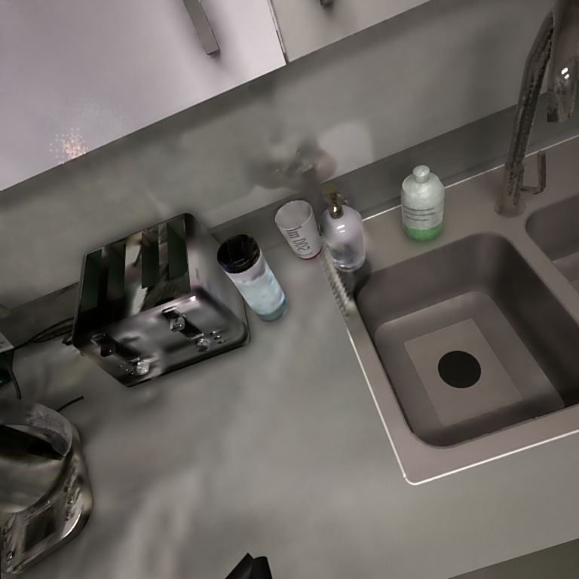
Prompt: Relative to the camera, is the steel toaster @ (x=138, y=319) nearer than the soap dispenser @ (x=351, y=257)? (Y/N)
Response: Y

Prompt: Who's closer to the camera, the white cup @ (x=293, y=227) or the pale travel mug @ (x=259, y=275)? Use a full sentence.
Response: Between the white cup @ (x=293, y=227) and the pale travel mug @ (x=259, y=275), the one that comes first in depth is the pale travel mug.

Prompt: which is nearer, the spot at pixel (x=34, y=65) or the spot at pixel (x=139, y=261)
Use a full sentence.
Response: Weighing the spot at pixel (x=34, y=65) against the spot at pixel (x=139, y=261) for camera distance, the nearer is the spot at pixel (x=34, y=65).

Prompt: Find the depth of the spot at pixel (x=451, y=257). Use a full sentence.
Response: The distance between the camera and the spot at pixel (x=451, y=257) comes out to 79.4cm.

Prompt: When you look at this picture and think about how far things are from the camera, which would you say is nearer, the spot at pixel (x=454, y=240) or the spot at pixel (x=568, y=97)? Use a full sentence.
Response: In the comparison between the spot at pixel (x=454, y=240) and the spot at pixel (x=568, y=97), the closer to the camera is the spot at pixel (x=568, y=97).

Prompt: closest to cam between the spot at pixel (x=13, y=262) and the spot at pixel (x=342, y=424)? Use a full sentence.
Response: Of the spot at pixel (x=342, y=424) and the spot at pixel (x=13, y=262), the one nearer the lens is the spot at pixel (x=342, y=424).

